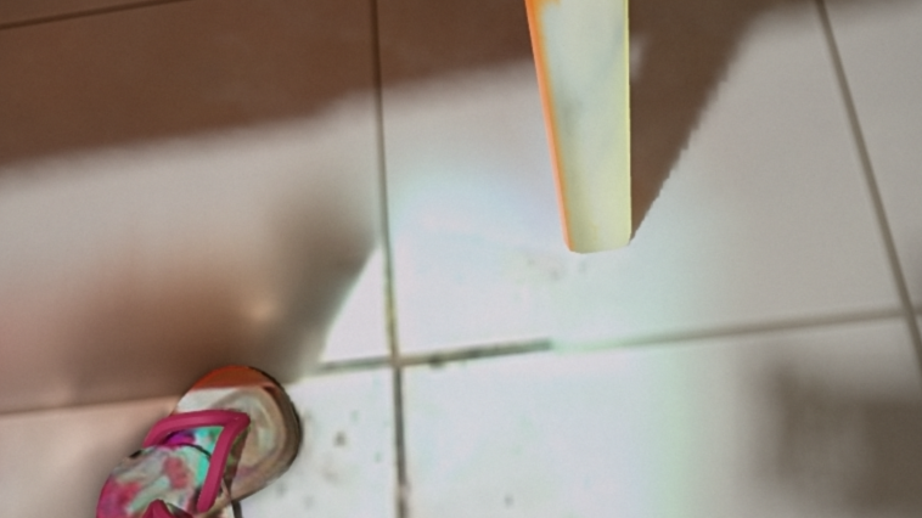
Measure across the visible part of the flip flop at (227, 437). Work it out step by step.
Physical span ≈ 9.3 cm
Edges: (187, 394), (271, 484)
Span in pixels = √((271 - 187)² + (484 - 394)²) = 123 px
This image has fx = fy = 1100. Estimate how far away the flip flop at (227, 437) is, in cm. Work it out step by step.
Distance = focal length × physical span / span in pixels = 1100 × 9.3 / 123 = 83.2 cm
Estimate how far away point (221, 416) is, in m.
0.78
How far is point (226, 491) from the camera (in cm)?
76.7
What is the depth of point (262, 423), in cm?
78.9
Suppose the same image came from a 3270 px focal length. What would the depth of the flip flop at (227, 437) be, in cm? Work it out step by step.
Distance = focal length × physical span / span in pixels = 3270 × 9.3 / 123 = 247.2 cm
